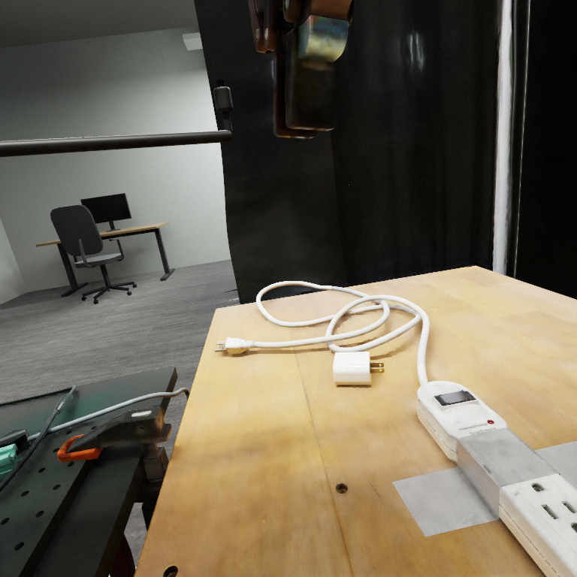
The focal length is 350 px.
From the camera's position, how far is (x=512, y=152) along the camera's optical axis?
2.312ft

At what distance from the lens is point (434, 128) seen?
744 millimetres

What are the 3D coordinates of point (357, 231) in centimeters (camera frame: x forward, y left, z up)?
(77.5, -15.3, 12.6)

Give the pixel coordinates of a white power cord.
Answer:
(419,313)

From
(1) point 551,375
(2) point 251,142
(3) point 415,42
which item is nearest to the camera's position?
(1) point 551,375

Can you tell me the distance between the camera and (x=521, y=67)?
0.65m

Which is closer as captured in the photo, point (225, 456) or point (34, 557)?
point (34, 557)

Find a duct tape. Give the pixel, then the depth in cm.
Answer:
[430, 504], 25.2 cm

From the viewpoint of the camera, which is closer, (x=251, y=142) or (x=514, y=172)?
(x=514, y=172)

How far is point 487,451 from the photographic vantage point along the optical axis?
0.838 feet

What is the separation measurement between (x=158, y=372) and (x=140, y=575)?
28.1cm

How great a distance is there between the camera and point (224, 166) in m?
0.87

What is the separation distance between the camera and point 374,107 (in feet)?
2.34

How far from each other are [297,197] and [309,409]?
603mm

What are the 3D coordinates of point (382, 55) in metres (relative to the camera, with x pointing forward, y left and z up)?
(0.691, -0.186, 0.463)

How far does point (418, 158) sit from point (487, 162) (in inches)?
5.58

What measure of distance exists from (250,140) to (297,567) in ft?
2.78

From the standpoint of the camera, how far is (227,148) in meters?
0.86

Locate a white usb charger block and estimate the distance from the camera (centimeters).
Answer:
(354, 373), 39.9 centimeters

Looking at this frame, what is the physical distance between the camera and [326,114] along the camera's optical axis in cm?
15.4
